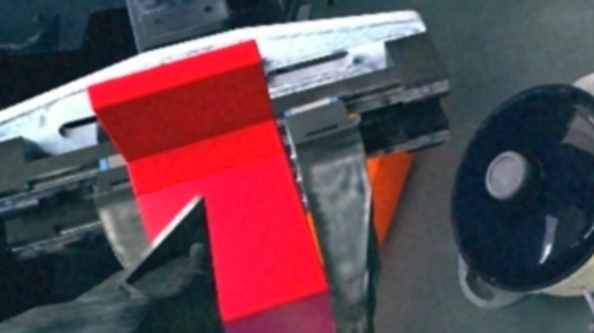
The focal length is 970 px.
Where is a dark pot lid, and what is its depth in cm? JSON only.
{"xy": [555, 140], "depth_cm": 52.0}
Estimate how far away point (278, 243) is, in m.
0.162
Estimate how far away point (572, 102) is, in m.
0.523
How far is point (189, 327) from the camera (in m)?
0.093
